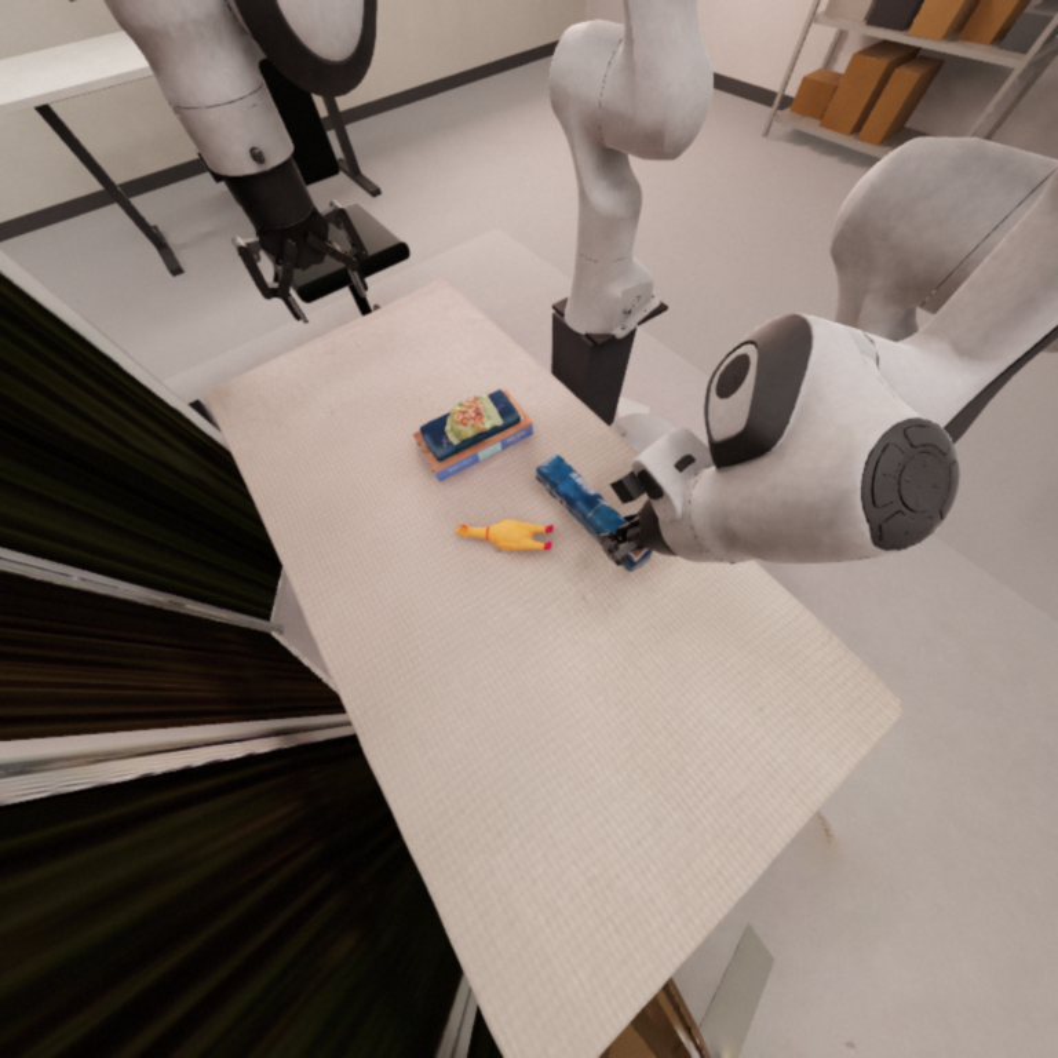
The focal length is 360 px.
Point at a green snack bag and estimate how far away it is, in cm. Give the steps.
Pixel: (471, 412)
Edges: (445, 428), (494, 407)
Apparent size = √((494 − 445)² + (428 − 407)²) = 53 px
True size ≈ 9.5 cm
Distance from the camera = focal length × true size / apparent size = 360 × 9.5 / 53 = 64.5 cm
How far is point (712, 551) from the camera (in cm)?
30.0
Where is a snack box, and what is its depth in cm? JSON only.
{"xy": [469, 453], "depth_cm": 62.3}
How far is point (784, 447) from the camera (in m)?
0.229
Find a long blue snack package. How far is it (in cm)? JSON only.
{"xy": [582, 498], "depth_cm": 53.7}
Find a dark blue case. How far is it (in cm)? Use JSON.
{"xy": [507, 413], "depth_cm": 63.4}
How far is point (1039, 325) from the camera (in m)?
0.211
